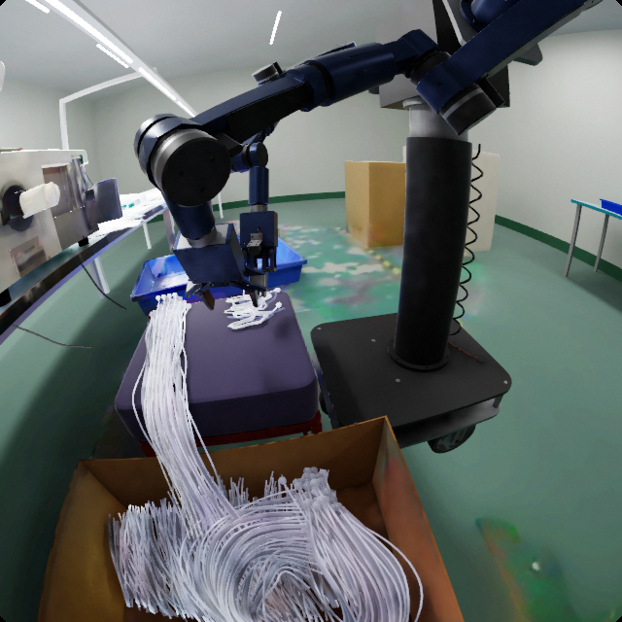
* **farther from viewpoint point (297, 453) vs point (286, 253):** point (286, 253)
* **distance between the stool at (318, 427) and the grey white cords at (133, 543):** 47.1 cm
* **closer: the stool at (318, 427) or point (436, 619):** point (436, 619)
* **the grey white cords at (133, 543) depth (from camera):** 39.4 cm
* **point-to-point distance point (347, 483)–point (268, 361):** 38.9 cm
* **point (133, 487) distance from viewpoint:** 51.3 cm
